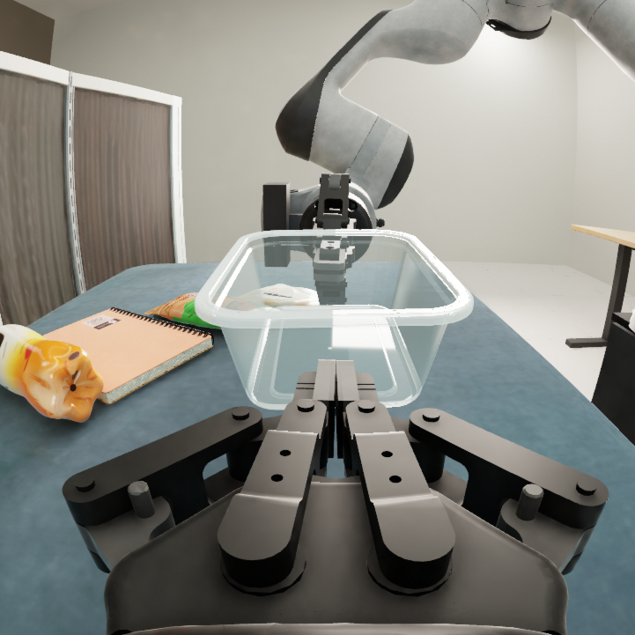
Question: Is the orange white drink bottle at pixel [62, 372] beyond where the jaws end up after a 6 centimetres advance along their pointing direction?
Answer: Yes.

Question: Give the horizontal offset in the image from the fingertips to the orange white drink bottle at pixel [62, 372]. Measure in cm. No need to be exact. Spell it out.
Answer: Left by twenty-one centimetres.

